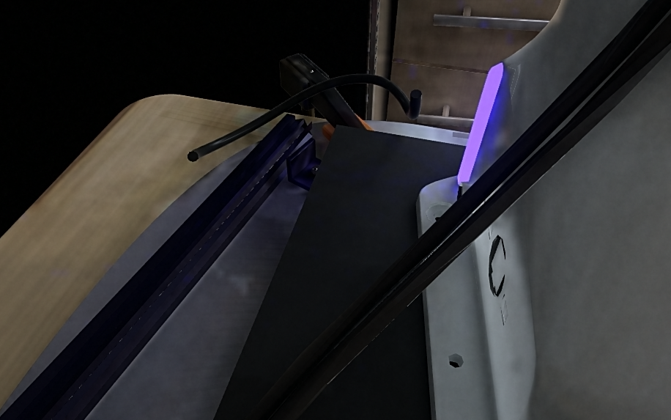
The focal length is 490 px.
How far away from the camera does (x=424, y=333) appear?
0.680 feet

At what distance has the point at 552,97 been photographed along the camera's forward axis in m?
0.164

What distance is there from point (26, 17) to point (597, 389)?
668mm

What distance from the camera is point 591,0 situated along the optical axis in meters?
0.149

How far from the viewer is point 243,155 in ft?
1.158

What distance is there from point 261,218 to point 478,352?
0.541 ft

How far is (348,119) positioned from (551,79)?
0.195 meters

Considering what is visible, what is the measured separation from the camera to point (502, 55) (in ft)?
2.010

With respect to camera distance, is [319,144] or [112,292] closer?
[112,292]

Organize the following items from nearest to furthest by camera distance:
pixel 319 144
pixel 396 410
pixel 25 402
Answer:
pixel 396 410
pixel 25 402
pixel 319 144

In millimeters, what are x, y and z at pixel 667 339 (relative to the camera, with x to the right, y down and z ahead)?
(86, 34, 125)

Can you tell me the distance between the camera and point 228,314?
0.264 m

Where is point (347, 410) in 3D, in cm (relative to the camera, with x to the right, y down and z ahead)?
(0.5, 7.5, 18.5)

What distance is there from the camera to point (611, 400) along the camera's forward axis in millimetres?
128

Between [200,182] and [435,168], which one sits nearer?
[435,168]

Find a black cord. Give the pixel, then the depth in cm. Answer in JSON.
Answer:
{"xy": [412, 112], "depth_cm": 28.2}

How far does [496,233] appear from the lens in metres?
0.192
